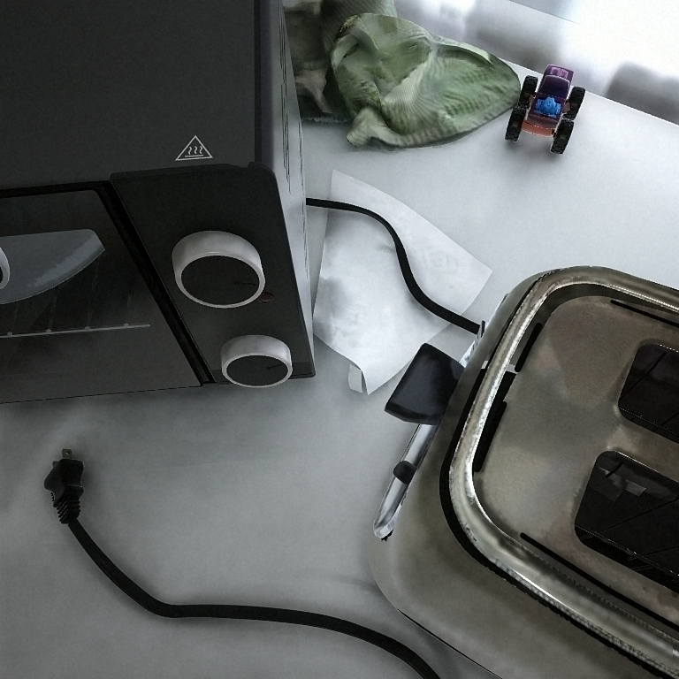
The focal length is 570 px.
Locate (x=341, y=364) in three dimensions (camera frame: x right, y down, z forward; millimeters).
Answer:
(2, 19, 425)

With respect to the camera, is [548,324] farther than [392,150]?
No

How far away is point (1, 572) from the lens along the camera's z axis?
0.375 metres

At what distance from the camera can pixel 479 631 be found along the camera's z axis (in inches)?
9.21

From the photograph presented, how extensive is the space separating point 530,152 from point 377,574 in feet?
1.220

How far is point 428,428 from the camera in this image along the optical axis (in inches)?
14.11

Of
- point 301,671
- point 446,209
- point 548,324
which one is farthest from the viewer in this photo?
point 446,209

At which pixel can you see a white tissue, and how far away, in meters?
(348, 294), 0.441 meters

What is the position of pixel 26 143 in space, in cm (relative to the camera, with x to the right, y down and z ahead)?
(-13.9, -8.7, 25.5)

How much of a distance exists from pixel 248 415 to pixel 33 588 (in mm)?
174

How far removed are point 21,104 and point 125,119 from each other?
53 mm

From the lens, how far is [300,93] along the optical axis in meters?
0.522

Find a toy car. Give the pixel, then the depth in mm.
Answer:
(558, 91), 465 mm

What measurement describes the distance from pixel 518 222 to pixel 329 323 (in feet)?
0.596

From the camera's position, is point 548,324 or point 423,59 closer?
point 548,324

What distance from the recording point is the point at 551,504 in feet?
0.664

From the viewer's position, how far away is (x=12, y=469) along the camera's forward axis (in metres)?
0.404

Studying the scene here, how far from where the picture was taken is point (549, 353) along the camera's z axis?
0.744 feet

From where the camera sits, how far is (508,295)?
0.828 ft
